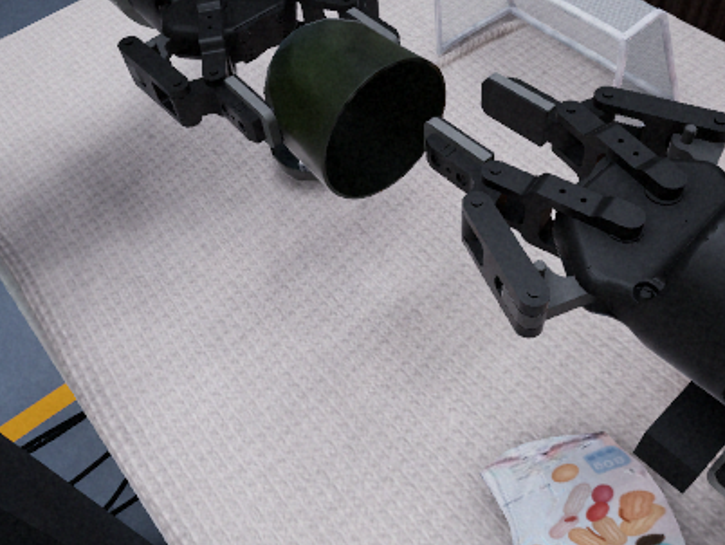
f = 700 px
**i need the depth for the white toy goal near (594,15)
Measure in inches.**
About 19.4 inches from the camera.

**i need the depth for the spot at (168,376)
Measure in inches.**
About 19.7 inches from the camera.

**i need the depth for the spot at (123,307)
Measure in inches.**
About 21.1 inches from the camera.

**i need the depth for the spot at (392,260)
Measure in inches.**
About 21.1 inches from the camera.

